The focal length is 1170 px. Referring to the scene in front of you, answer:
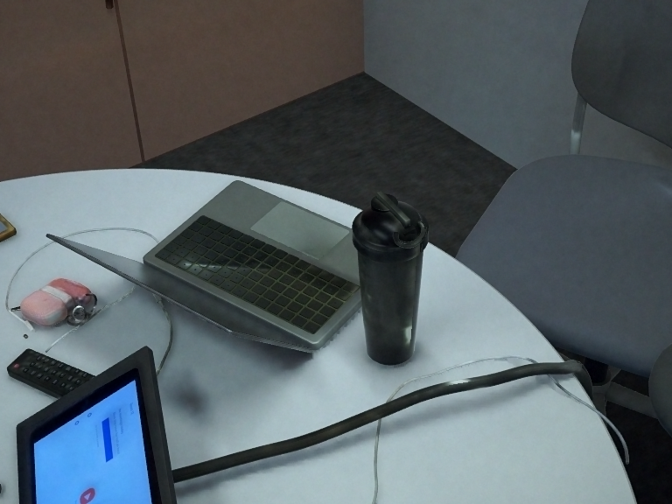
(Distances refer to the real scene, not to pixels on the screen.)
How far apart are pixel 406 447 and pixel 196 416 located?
267 millimetres

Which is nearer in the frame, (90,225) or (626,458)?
(626,458)

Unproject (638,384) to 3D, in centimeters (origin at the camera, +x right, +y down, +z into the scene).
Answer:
(63.0, 27.6, 243.5)

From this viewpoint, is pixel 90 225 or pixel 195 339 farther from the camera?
pixel 90 225

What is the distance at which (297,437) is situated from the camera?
1390 mm

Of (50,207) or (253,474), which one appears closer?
(253,474)

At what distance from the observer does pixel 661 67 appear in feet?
6.925

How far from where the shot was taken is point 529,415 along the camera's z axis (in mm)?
1449

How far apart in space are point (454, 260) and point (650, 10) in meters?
0.734

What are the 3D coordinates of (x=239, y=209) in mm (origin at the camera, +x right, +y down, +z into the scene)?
(-144, -63, 1739)

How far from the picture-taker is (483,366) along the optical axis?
151.2cm

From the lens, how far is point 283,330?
1553 mm

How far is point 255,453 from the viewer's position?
137.6cm

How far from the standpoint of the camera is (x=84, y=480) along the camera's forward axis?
1322mm

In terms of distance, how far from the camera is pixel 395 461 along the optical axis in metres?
1.401

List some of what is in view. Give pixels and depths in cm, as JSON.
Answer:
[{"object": "black shaker bottle", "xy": [391, 236], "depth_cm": 136.1}, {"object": "black remote control", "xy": [35, 371], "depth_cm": 150.5}, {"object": "thick dark cable", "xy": [259, 451], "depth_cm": 137.8}, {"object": "silver laptop", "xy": [281, 298], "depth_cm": 159.1}]

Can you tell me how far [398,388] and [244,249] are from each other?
33.1cm

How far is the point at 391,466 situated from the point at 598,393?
94.8cm
